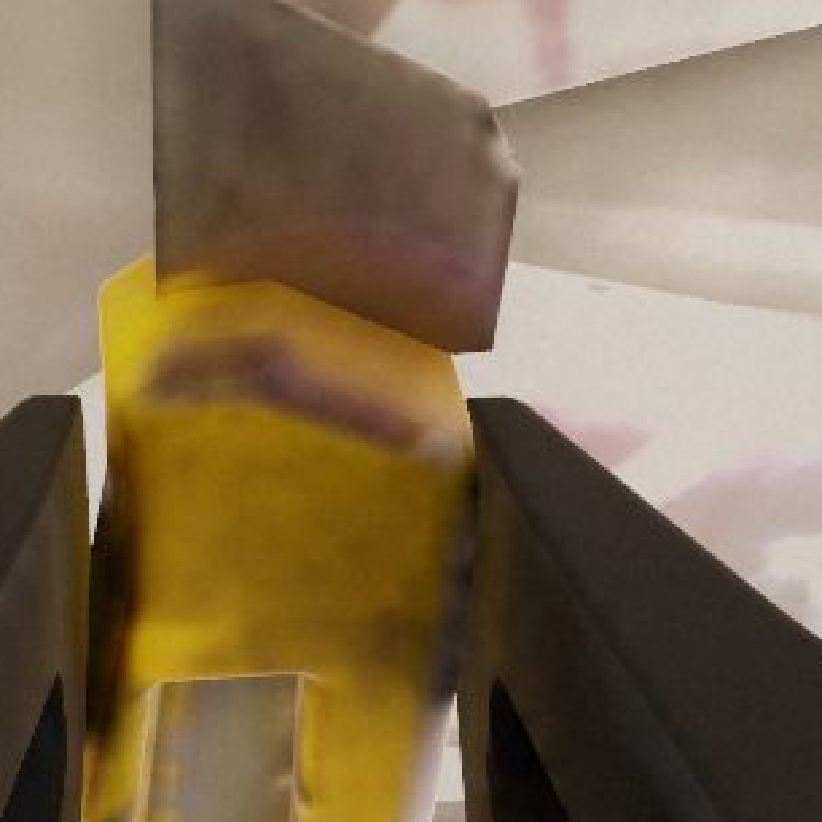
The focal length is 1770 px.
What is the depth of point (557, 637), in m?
0.07
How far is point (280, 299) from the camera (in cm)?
8.2
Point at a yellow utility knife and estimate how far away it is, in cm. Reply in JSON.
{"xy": [280, 240], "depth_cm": 8.1}
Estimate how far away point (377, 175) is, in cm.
7.9
